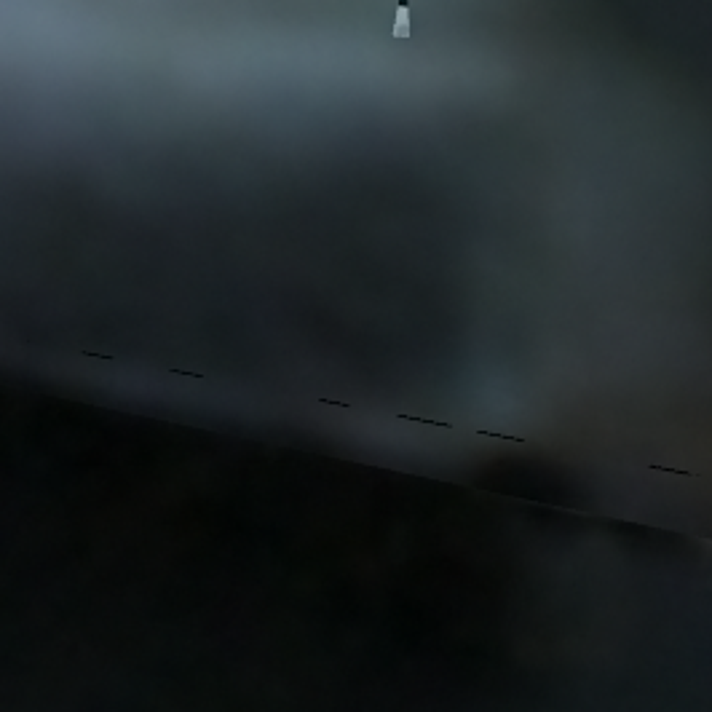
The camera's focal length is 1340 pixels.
**Question:** Answer this for the image: the point at column 625, row 62 closer to the camera than the point at column 167, row 220? Yes or no?
**Answer:** Yes.

**Question:** In this picture, how far from the camera is the point at column 483, row 215? Answer in cm. Number only.
**Answer:** 160

**Question:** Nearer to camera: the point at column 223, row 338, or the point at column 234, row 12?
**Answer:** point at column 234, row 12

**Question:** Can you measure the point at column 239, row 108 to the point at column 234, row 12? Answer in cm. Number only.
**Answer:** 13

**Question:** Where along the depth axis is the point at column 528, row 689, counting from the camera? Answer in cm. Number only.
**Answer:** 147

**Question:** How far from the point at column 223, row 338 is the point at column 483, row 215? Answer in cm. Number only.
**Answer:** 45

**Question:** Estimate how far from the lens the point at column 239, row 108 is. Answer in cm. Number only.
**Answer:** 169

